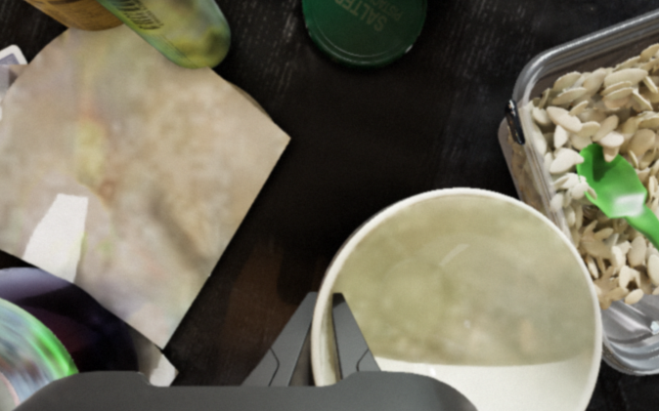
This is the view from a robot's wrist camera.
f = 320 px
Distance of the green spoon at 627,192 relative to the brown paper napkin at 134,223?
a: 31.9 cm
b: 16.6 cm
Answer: a: 31.9 cm
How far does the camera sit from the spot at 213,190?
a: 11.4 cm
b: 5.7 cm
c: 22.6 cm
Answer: c: 22.6 cm
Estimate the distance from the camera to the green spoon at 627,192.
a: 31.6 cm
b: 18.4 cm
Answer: b: 18.4 cm
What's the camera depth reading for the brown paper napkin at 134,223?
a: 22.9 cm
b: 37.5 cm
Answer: a: 22.9 cm
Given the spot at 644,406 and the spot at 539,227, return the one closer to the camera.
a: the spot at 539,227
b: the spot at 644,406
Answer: a: the spot at 539,227
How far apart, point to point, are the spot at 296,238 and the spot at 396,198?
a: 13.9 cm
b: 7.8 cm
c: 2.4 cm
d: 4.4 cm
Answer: b: 7.8 cm
